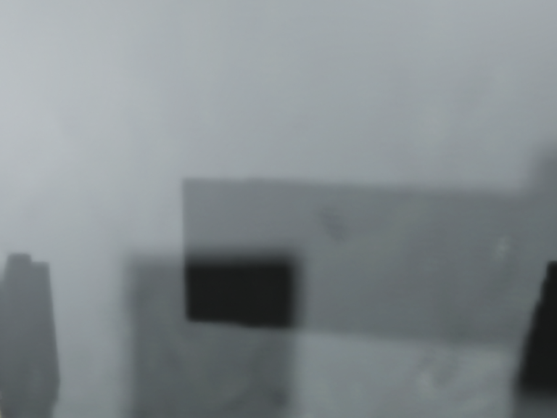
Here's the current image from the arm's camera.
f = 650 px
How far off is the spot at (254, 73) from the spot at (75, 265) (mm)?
It comes to 46 millimetres.
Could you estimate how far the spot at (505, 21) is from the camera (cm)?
9.1 centimetres.
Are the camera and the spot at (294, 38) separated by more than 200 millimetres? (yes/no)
no
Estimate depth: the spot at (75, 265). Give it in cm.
The camera is 11.2 centimetres from the spot at (75, 265).
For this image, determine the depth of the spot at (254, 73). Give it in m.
Approximately 0.099 metres.
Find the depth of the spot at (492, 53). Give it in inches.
It's about 3.6 inches away.
